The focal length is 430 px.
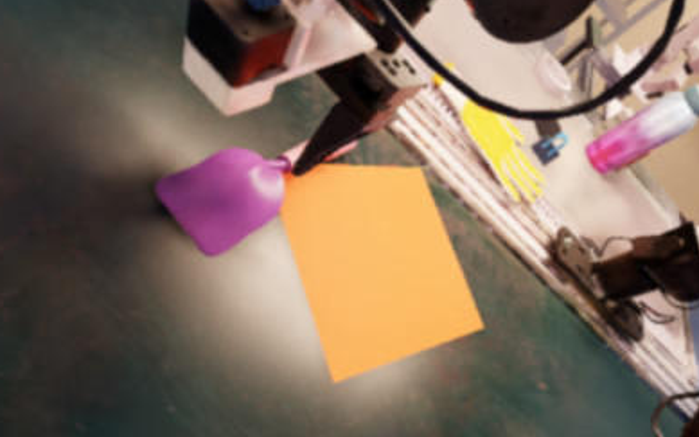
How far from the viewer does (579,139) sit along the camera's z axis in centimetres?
85.4

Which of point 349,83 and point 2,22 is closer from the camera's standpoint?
point 349,83

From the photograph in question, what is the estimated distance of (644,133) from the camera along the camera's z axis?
0.750 m

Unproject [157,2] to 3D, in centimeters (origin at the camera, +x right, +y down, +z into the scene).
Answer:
(-16.6, -18.6, 41.6)

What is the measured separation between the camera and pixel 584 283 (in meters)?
0.571

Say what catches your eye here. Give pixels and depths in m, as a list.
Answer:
- drinking bottle (635, 135): 0.760 m
- purple shovel (205, 204): 0.330 m

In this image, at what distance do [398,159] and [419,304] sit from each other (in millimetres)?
176

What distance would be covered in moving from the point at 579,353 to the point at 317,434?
0.398 meters

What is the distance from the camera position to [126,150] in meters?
0.334

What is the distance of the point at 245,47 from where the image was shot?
176mm

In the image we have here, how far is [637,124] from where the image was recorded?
2.488ft

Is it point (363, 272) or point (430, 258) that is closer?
point (363, 272)

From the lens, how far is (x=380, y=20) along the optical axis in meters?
0.205

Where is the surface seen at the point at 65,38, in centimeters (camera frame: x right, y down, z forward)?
(-20.7, -12.9, 35.1)

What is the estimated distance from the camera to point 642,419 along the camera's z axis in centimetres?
54.2

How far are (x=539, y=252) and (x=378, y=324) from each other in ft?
1.076

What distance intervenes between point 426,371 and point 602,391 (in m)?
0.306

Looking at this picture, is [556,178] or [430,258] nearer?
[430,258]
